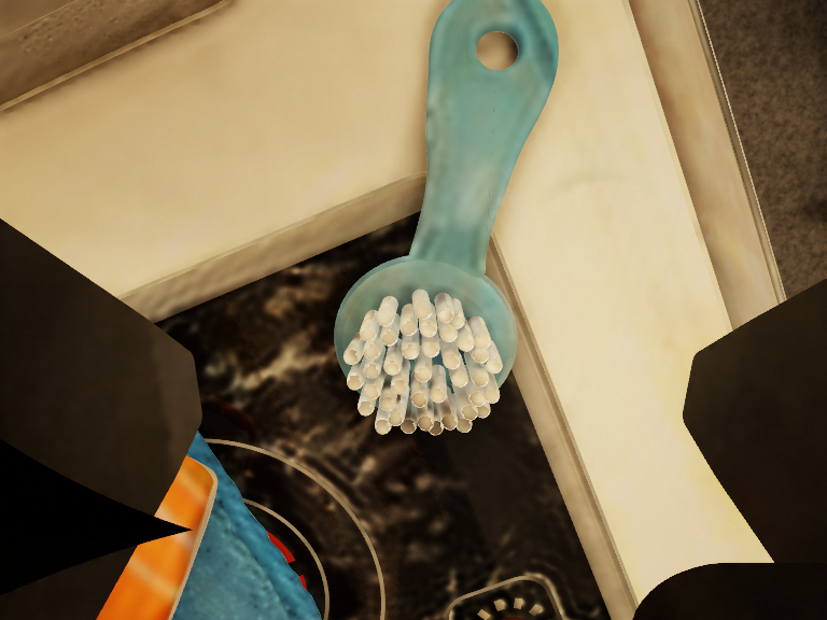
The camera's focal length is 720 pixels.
> Fingertips to the point at [342, 496]: how far?
A) 40.0 centimeters B) 8.8 centimeters C) 18.7 centimeters D) 85.4 centimeters
B
> How far to go forward till I'm level with the blue brush near [462, 333]?
A) 4.0 centimeters B) 2.8 centimeters C) 5.7 centimeters
A
> Measure the sideways offset of the blue brush near [462, 333] from the jaws. (in cm)
right by 0.6 centimeters
> Within 2 centimeters, is the end effector aimed at the point at [334, 360]?
A) No B) Yes
A
> From the tips of the fingers, how far forward along the approach axis is the point at [356, 335]?
A) 4.8 centimeters B) 2.2 centimeters C) 10.5 centimeters
A
